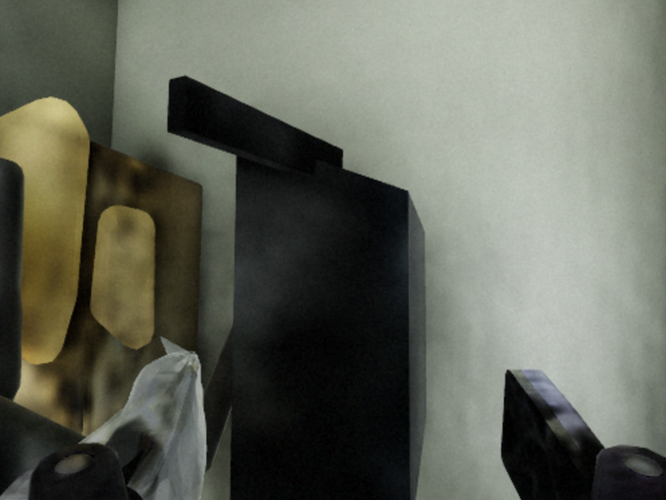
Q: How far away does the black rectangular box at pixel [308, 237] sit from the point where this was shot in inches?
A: 5.7in
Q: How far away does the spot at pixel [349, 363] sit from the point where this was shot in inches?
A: 5.7in
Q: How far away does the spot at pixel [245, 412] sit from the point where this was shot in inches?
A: 5.4in
